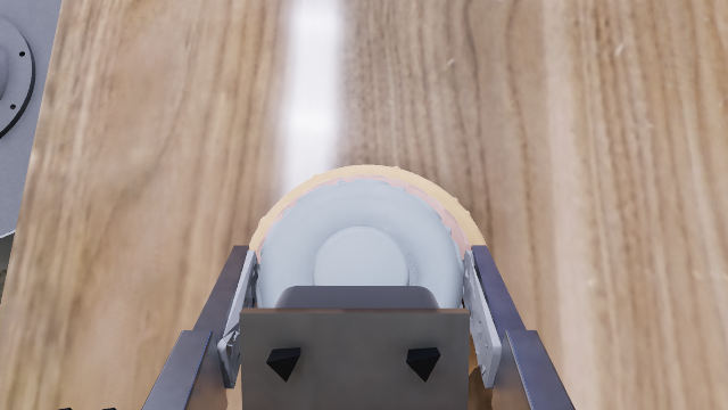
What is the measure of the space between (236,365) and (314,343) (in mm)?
77

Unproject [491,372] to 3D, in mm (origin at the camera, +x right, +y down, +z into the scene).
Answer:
(30, 40, 124)

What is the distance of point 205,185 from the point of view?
0.691ft

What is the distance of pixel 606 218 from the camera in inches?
8.16

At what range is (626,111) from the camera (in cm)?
21.8

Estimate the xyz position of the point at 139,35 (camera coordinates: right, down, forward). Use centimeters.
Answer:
(-9.8, -7.4, 22.7)

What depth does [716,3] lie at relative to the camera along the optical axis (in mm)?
231

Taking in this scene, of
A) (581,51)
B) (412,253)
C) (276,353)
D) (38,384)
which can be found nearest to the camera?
(276,353)

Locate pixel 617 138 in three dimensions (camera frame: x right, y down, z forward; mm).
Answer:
(105, -28, 215)

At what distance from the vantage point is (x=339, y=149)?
214 mm

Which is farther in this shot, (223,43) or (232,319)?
(223,43)

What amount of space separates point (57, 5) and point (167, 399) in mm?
922

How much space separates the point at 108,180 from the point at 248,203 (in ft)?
0.19

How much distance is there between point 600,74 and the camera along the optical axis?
8.76 inches

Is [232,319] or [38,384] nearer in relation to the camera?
[232,319]

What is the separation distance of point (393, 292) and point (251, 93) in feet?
0.54

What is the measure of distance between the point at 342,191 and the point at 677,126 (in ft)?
0.50

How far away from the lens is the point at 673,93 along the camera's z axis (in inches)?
8.68

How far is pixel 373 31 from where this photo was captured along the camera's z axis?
0.747ft

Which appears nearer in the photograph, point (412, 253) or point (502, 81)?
point (412, 253)

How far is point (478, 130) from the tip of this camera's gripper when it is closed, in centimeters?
9.1

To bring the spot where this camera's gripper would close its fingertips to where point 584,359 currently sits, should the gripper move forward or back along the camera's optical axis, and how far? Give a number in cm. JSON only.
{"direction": "forward", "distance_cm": 3.7}

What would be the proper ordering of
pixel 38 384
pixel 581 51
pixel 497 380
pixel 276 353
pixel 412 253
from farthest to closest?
pixel 581 51 > pixel 38 384 > pixel 412 253 > pixel 497 380 > pixel 276 353

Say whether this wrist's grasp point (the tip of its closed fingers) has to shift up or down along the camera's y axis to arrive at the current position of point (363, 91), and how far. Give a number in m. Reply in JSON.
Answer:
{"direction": "up", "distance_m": 0.067}

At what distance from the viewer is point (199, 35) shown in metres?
0.23

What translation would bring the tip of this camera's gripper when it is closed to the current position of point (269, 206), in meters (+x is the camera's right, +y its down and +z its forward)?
(-0.037, -0.019, 0.051)

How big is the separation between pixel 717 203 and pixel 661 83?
5.5 cm
